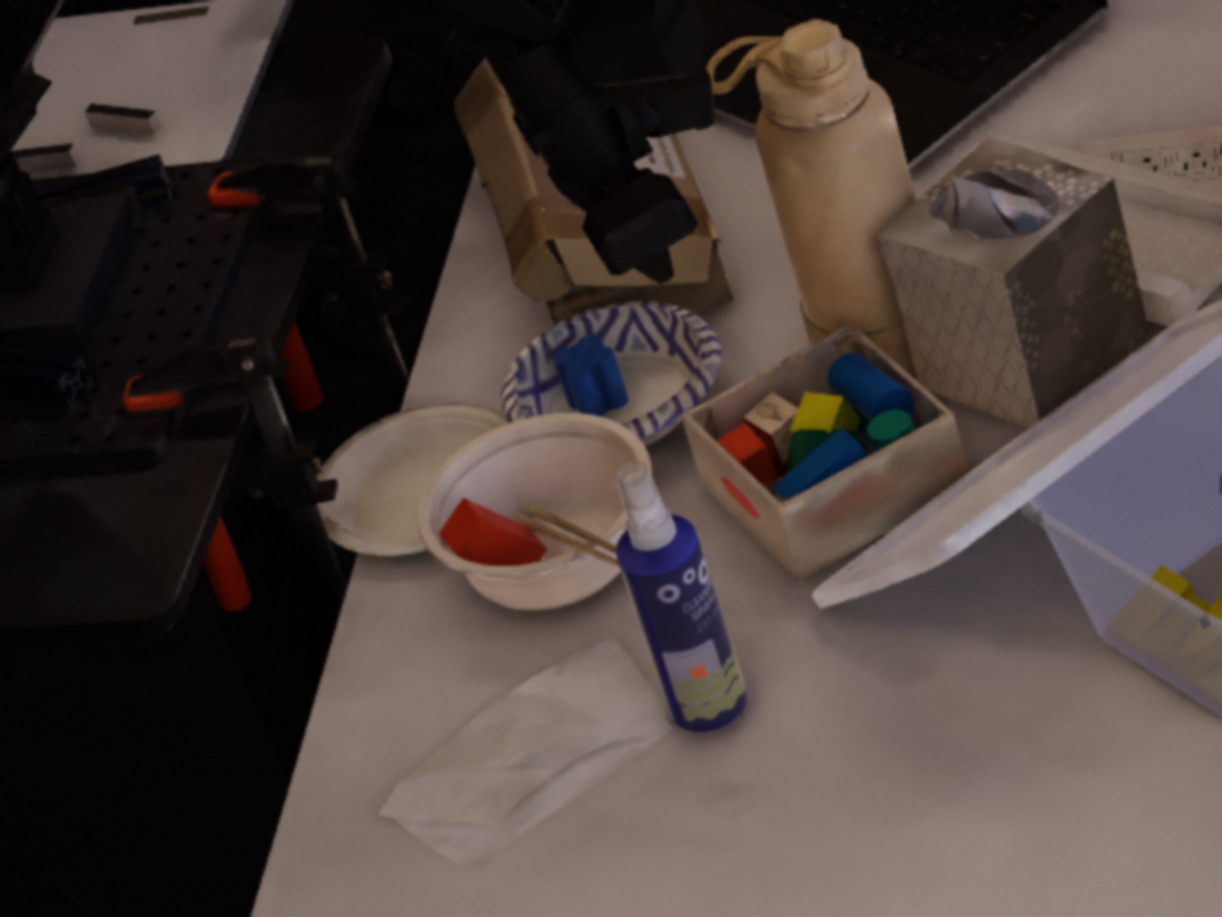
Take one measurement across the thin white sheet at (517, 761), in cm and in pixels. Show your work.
Physical span ≈ 17.9 cm
Endpoints: (412, 834), (643, 674)
Span in the image = √((643 − 412)² + (834 − 674)²) = 281 px
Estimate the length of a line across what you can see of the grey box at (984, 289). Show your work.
Physical span ≈ 15.3 cm
Endpoints: (901, 312), (1130, 249)
Span in the image = √((1130 − 901)² + (312 − 249)²) = 238 px
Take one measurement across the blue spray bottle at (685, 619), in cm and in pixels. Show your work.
Physical span ≈ 5.0 cm
Endpoints: (642, 634), (721, 607)
Span in the image = √((721 − 642)² + (634 − 607)²) = 83 px
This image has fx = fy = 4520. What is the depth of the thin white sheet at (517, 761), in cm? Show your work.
Distance from the camera = focal length × physical span / span in the image = 4520 × 17.9 / 281 = 287.9 cm
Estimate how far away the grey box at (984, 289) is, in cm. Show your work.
Distance from the camera = focal length × physical span / span in the image = 4520 × 15.3 / 238 = 290.6 cm
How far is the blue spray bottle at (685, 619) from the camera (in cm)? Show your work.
Distance from the camera = focal length × physical span / span in the image = 4520 × 5.0 / 83 = 272.3 cm
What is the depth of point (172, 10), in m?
3.281
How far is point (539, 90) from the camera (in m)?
2.726
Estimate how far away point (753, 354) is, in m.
3.055
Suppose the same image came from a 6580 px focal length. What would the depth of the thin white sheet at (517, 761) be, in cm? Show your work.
Distance from the camera = focal length × physical span / span in the image = 6580 × 17.9 / 281 = 419.2 cm
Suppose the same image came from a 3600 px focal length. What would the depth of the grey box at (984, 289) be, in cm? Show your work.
Distance from the camera = focal length × physical span / span in the image = 3600 × 15.3 / 238 = 231.4 cm
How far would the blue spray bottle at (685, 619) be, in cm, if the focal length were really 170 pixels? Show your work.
Distance from the camera = focal length × physical span / span in the image = 170 × 5.0 / 83 = 10.2 cm
